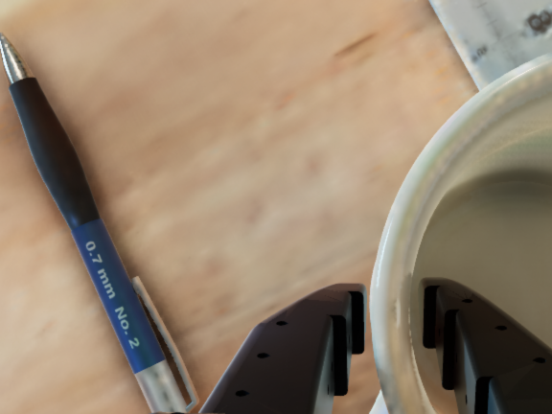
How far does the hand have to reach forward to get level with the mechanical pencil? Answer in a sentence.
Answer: It's 11.4 centimetres.
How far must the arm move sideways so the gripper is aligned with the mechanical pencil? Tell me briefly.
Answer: Something like 8.4 centimetres left.
